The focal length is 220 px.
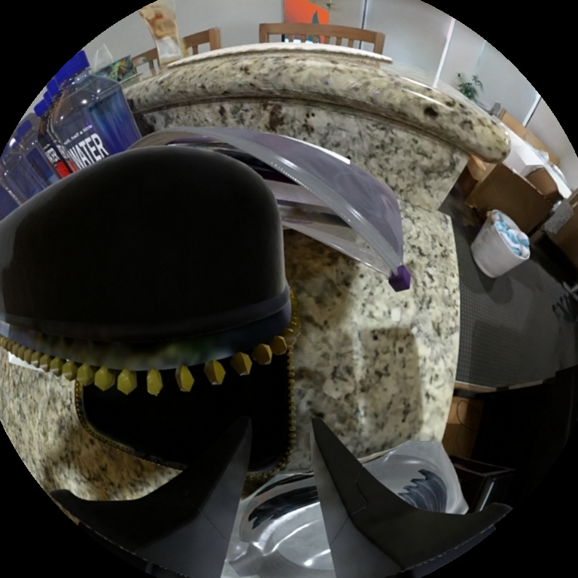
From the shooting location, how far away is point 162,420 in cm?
10.4

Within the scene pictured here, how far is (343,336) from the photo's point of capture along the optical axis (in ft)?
0.432

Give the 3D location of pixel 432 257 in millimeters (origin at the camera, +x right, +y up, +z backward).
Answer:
(122, 27, -157)

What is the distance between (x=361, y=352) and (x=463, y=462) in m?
1.204

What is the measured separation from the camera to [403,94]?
0.091 m

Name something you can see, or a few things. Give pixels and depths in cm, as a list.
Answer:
- black case [191,293]: 2.0 cm
- round woven placemat [281,48]: 12.4 cm
- white bin [494,246]: 94.2 cm

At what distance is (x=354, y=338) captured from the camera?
0.131 m

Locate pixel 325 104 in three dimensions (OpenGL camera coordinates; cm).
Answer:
(2.9, 14.5, -12.7)

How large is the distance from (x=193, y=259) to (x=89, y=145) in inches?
7.91

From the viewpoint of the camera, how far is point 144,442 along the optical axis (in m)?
0.087

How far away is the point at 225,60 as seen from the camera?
0.104 metres

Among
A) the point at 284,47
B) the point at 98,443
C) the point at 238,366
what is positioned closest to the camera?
the point at 238,366

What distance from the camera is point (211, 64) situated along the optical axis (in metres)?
0.105

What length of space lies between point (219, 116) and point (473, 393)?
1412 mm

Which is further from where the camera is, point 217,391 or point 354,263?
point 354,263

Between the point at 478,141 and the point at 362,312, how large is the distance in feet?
0.525

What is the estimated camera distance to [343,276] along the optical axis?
149 mm

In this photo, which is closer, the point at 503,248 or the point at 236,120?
the point at 236,120
